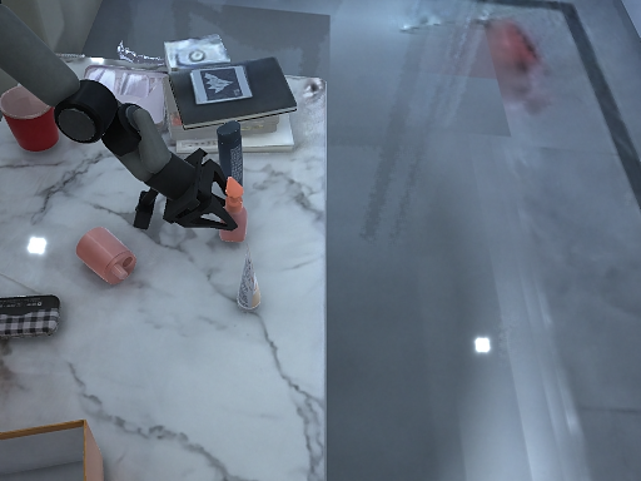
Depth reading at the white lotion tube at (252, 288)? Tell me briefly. The distance between the lens and the white lotion tube at (252, 288) is 855 mm.
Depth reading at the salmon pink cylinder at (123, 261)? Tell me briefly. The distance between the lens and the salmon pink cylinder at (123, 261) is 899 mm.
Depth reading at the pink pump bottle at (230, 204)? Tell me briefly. The distance between the lens and the pink pump bottle at (230, 204) is 925 mm.
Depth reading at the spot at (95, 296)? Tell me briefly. The distance between the lens and the spot at (95, 296) is 909 mm.
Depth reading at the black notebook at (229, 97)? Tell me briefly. The distance between the lens and the black notebook at (229, 97) is 1114 mm.
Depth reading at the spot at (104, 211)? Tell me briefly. The distance between the lens and the spot at (104, 211) is 1004 mm.
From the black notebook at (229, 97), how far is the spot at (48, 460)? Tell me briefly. The distance separating the black notebook at (229, 97) and the spot at (48, 460) is roughly 642 mm.
